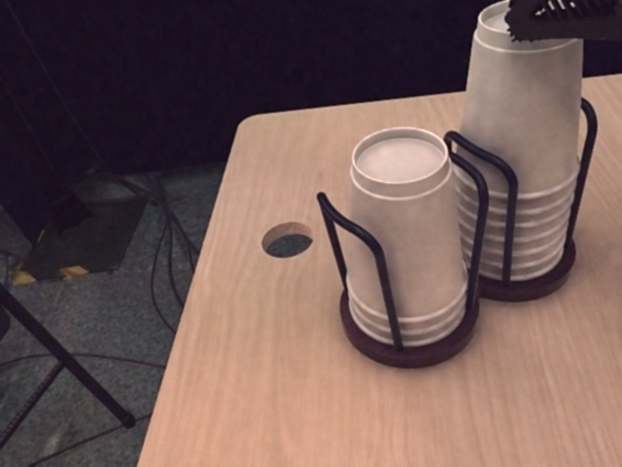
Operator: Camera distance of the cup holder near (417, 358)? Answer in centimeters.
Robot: 39 cm
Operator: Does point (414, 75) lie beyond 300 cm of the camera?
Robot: no
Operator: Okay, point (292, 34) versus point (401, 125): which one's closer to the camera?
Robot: point (401, 125)
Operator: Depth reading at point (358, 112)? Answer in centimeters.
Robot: 68 cm
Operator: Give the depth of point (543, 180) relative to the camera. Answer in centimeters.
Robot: 37 cm
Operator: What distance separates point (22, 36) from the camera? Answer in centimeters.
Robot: 149 cm
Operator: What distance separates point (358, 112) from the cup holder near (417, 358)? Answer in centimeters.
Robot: 38 cm
